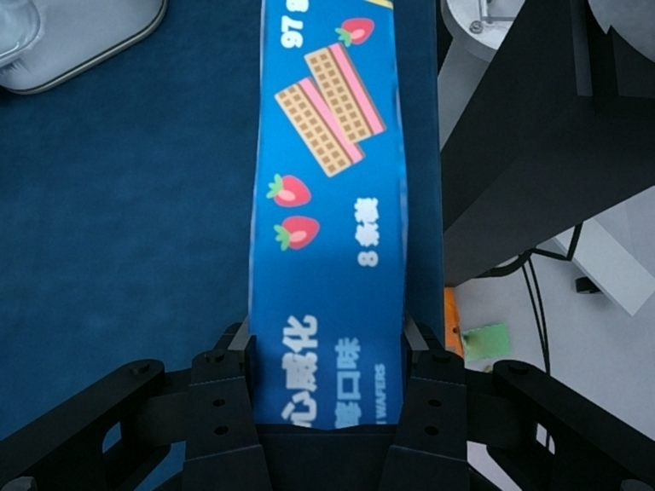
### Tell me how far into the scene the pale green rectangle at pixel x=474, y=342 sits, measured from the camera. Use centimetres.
88.7

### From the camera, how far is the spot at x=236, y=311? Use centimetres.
22.2

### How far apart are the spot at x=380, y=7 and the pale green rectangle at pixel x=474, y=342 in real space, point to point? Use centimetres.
85.0

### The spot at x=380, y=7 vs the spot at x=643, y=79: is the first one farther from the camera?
no

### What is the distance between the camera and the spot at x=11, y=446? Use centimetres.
7.5

